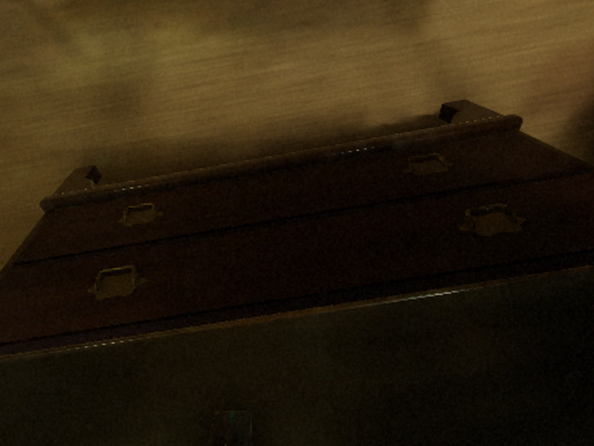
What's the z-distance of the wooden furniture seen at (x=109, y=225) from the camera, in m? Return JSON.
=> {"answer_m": 0.526}
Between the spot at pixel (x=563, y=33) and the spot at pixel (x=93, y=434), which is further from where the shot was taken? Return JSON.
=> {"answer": "spot at pixel (x=563, y=33)"}
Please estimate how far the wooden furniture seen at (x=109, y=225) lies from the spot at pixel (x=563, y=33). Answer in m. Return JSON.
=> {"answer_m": 1.059}
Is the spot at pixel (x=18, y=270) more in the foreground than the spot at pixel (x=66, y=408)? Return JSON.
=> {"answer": false}
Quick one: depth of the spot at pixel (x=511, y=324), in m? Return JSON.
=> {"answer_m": 0.142}
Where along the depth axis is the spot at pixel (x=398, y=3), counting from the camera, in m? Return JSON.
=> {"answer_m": 0.684}
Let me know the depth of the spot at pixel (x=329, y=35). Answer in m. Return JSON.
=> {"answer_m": 0.687}
